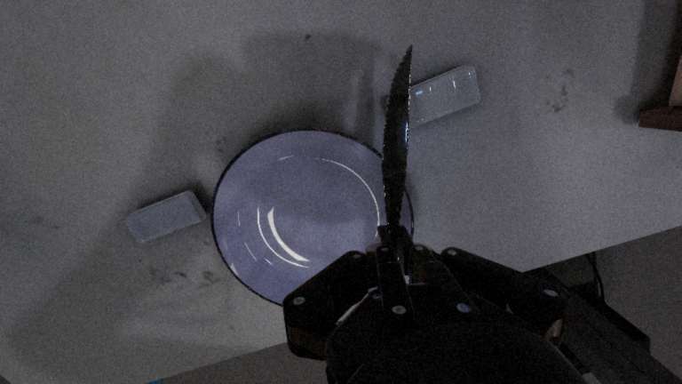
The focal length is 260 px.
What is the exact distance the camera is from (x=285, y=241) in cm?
26.0

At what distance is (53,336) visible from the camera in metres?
0.321

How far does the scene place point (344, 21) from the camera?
0.680 feet

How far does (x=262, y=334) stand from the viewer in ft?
1.046

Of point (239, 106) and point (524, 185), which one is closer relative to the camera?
point (239, 106)

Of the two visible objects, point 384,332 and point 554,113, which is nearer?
point 384,332

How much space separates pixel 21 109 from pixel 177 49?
158 millimetres

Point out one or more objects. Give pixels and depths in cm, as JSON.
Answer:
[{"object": "table knife", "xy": [392, 176], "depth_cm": 18.1}]

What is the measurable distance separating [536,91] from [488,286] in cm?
19.0

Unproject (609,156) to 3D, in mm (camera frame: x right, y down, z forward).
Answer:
(254, -34, 243)

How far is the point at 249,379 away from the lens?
1124 mm

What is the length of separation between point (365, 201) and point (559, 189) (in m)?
0.194

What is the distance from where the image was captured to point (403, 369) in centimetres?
6.2

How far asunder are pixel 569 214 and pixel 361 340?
283 mm

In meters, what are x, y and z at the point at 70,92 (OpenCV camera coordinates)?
(-0.238, -0.088, 0.226)

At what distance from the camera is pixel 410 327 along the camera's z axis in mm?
99

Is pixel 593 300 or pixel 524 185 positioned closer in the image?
pixel 524 185

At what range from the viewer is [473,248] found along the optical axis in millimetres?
277
